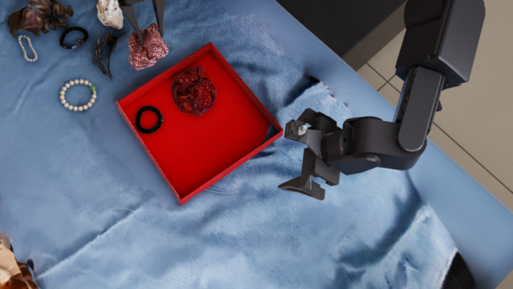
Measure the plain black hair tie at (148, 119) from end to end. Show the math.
Real size ~ 5.4 cm
Edge pixels: (135, 117), (162, 122)
Size in the image = sqrt((162 - 135)**2 + (122 - 117)**2) = 27 px
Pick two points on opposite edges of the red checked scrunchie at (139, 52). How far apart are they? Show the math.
Real size ~ 7.4 cm
Edge pixels: (129, 55), (163, 39)
Size in the image = sqrt((163 - 129)**2 + (55 - 39)**2) = 38 px
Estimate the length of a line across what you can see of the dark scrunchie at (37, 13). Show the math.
Real size ~ 12.7 cm
Edge pixels: (7, 19), (71, 17)
Size in the image = sqrt((71 - 7)**2 + (19 - 17)**2) = 64 px
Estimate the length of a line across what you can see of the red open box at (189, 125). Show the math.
Real size ~ 24.5 cm
Edge pixels: (147, 154), (248, 87)
Size in the image = sqrt((248 - 147)**2 + (154 - 87)**2) = 121 px
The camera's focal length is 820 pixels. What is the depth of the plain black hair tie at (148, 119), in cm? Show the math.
Distance = focal length * real size / size in the image = 820 * 5.4 / 27 = 164.0 cm
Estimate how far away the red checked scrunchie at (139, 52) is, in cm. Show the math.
Distance = focal length * real size / size in the image = 820 * 7.4 / 38 = 159.7 cm
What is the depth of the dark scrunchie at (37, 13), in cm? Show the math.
Distance = focal length * real size / size in the image = 820 * 12.7 / 64 = 162.7 cm
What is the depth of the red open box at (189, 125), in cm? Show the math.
Distance = focal length * real size / size in the image = 820 * 24.5 / 121 = 166.0 cm
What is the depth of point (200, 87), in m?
1.59
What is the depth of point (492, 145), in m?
2.15
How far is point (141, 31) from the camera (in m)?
1.52
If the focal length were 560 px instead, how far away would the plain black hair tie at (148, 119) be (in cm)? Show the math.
Distance = focal length * real size / size in the image = 560 * 5.4 / 27 = 112.0 cm
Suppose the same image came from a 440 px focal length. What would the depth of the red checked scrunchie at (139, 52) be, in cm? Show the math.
Distance = focal length * real size / size in the image = 440 * 7.4 / 38 = 85.7 cm
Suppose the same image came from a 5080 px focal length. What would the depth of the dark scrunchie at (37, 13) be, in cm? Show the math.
Distance = focal length * real size / size in the image = 5080 * 12.7 / 64 = 1008.1 cm
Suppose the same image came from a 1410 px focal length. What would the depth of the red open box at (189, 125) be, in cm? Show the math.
Distance = focal length * real size / size in the image = 1410 * 24.5 / 121 = 285.5 cm
